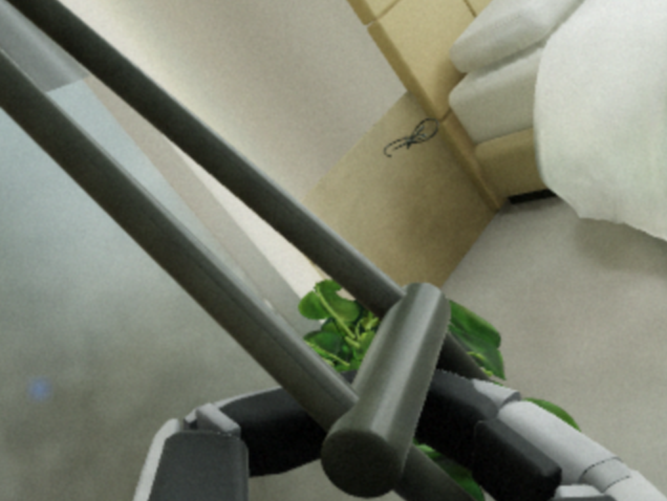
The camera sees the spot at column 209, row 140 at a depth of 0.18 m.
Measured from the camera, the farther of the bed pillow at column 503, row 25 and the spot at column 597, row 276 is the bed pillow at column 503, row 25.
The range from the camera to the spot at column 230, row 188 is 0.18 m.
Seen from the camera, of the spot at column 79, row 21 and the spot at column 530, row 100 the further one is the spot at column 530, row 100.
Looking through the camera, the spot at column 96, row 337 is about 0.79 m away.
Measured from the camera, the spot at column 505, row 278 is 2.00 m away.
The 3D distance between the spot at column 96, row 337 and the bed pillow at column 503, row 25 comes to 1.61 m.
